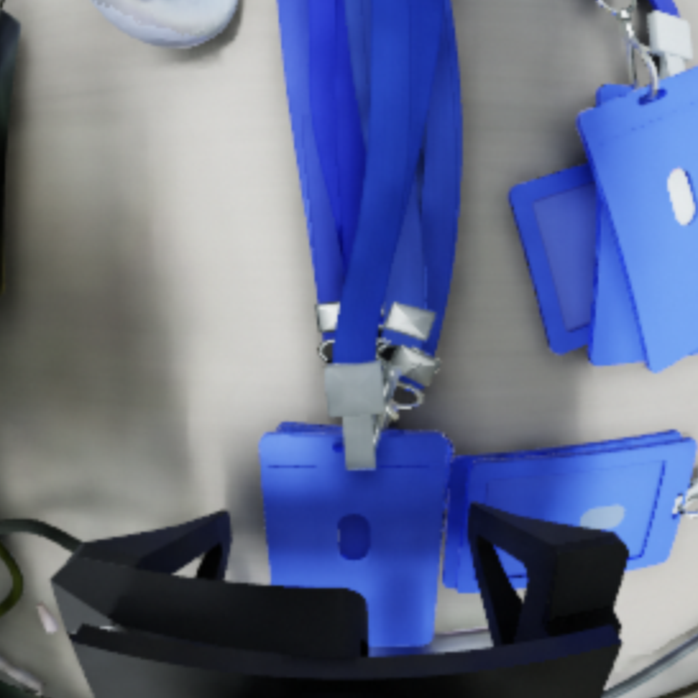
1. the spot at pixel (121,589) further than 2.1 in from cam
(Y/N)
Y.
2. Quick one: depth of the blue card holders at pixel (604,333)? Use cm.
~18.5 cm.
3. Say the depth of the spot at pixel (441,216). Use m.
~0.179 m.
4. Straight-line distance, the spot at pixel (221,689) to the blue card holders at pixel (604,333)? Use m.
~0.175 m.
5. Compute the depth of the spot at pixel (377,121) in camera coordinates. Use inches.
~6.4 in.
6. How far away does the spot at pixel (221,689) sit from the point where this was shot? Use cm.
~8.0 cm.
